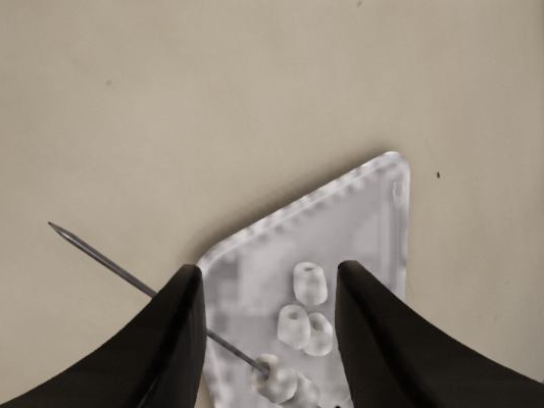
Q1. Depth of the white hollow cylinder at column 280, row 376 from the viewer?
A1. Close to 21.7 cm.

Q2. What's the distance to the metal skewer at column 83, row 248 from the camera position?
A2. Roughly 12.9 cm.

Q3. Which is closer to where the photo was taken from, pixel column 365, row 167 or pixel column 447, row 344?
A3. pixel column 447, row 344

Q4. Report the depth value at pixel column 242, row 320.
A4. Pixel column 242, row 320 sits about 28.6 cm away.

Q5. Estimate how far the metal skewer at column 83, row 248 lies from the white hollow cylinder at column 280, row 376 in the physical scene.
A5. It's about 12.8 cm.

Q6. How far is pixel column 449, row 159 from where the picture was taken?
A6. About 39.3 cm.

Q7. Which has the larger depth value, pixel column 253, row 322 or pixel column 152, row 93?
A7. Pixel column 253, row 322 is further away.

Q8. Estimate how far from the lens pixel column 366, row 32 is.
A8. About 27.6 cm.

